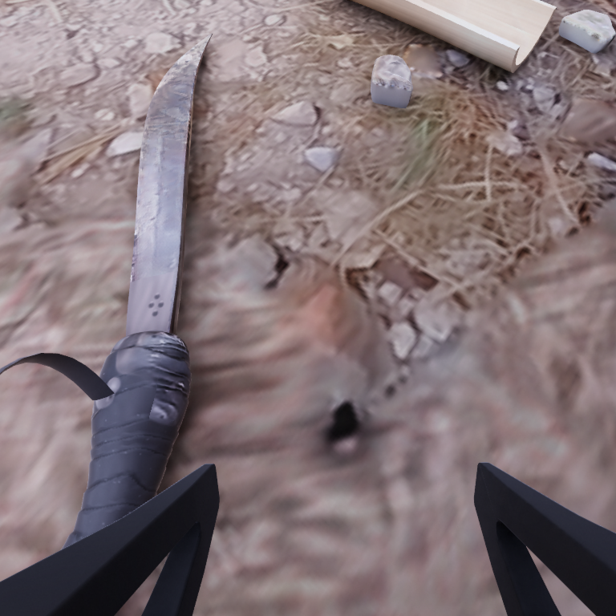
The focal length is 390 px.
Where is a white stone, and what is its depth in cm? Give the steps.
Pixel: (597, 31)
Endpoints: (566, 16), (611, 40)
Apparent size = √((611 - 566)² + (40 - 16)²) = 51 px
Actual size ≈ 4.4 cm
Depth = focal length · actual size / apparent size = 390 · 4.4 / 51 = 33.6 cm
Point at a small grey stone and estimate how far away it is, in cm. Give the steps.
Pixel: (392, 79)
Endpoints: (388, 105), (396, 56)
Apparent size = √((396 - 388)² + (105 - 56)²) = 50 px
Actual size ≈ 3.8 cm
Depth = focal length · actual size / apparent size = 390 · 3.8 / 50 = 29.6 cm
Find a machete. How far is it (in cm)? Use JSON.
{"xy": [131, 460], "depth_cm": 17.0}
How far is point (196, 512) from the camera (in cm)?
9.3
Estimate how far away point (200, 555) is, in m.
0.096
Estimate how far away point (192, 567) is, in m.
0.091
